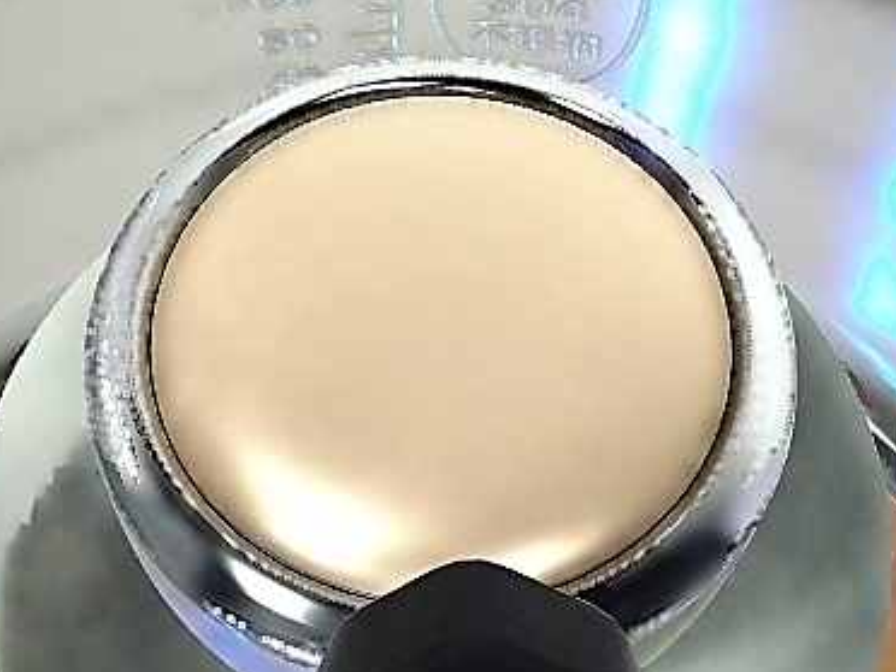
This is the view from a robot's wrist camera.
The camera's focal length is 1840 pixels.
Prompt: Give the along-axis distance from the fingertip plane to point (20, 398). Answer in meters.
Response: 0.015 meters

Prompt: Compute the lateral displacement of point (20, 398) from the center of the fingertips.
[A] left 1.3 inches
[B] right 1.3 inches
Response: A

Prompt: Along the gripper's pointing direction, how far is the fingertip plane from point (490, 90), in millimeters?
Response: 6 millimeters

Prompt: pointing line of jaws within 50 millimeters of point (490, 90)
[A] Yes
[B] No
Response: A

